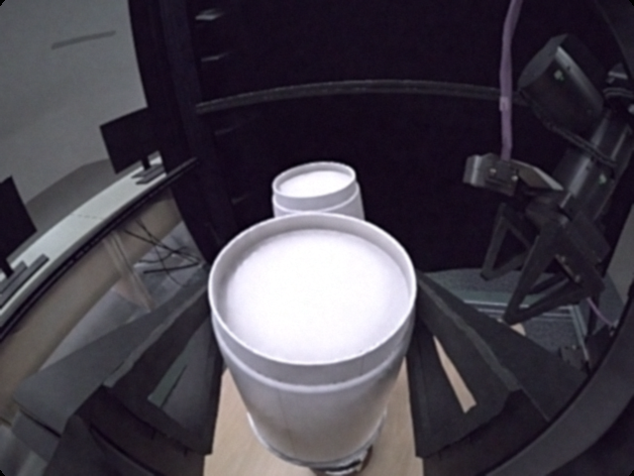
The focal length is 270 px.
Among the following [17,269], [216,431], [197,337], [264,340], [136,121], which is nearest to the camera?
[264,340]

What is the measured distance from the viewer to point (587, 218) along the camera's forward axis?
0.121 meters

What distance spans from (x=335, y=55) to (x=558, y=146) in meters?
1.346

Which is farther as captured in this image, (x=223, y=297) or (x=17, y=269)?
(x=17, y=269)

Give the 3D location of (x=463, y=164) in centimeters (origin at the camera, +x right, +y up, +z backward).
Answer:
(81.8, 41.3, -132.5)

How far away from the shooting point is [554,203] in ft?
0.445

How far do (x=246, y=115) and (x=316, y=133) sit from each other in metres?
0.463

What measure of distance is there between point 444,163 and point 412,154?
0.189 meters

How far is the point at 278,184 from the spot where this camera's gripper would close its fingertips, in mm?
121

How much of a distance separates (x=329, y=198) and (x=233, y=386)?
45.3 centimetres

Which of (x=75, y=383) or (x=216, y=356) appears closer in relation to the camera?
(x=75, y=383)

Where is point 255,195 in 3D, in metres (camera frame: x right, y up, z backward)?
(-0.427, 0.291, -1.819)

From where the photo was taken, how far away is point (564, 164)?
0.504 feet

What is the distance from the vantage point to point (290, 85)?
4.589 ft

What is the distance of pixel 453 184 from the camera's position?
1.416m

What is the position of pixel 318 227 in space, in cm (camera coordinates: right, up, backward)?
(0.1, 0.4, -10.2)

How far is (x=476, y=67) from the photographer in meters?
1.000

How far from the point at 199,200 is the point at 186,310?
63.51 inches

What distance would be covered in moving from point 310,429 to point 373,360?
0.131 feet

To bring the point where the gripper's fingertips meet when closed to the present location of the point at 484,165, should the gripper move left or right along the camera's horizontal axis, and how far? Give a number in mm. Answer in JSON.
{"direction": "right", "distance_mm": 132}

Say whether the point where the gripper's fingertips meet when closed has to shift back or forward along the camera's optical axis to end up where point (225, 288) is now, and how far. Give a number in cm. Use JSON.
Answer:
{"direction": "back", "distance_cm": 2.1}

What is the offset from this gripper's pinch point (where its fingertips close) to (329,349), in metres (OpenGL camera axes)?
(0.004, -0.010, 0.037)

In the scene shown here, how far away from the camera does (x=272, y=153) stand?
171.1 centimetres

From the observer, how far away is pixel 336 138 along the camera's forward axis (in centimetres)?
151.3

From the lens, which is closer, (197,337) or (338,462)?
(197,337)

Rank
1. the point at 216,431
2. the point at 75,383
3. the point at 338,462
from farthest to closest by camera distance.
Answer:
the point at 216,431, the point at 338,462, the point at 75,383

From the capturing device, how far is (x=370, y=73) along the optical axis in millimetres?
1223
